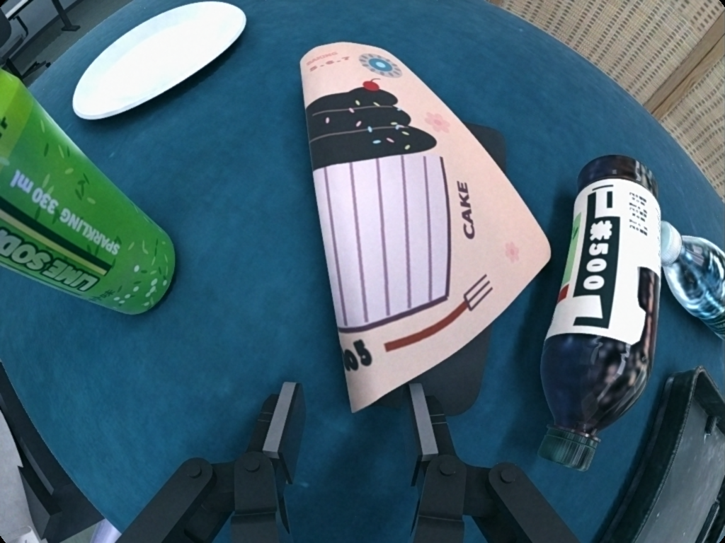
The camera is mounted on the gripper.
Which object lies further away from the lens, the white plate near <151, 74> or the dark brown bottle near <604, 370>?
The white plate, it's more distant.
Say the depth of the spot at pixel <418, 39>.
Roughly 24.6 cm from the viewpoint.
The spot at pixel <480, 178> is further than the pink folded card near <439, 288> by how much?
Just about 5.2 cm.
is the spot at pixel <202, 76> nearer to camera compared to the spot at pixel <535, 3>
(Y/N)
Y
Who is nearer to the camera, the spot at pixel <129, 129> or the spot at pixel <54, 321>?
I'd say the spot at pixel <54, 321>.
